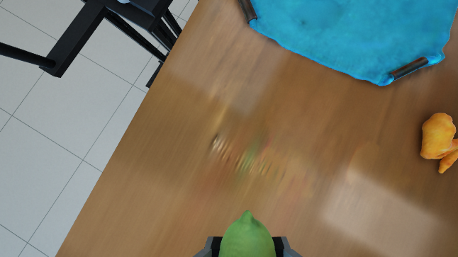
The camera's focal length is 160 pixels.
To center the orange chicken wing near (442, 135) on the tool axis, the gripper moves 9.2 inches right and 3.7 inches up.
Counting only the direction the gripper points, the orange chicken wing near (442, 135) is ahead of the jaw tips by 1.5 inches.
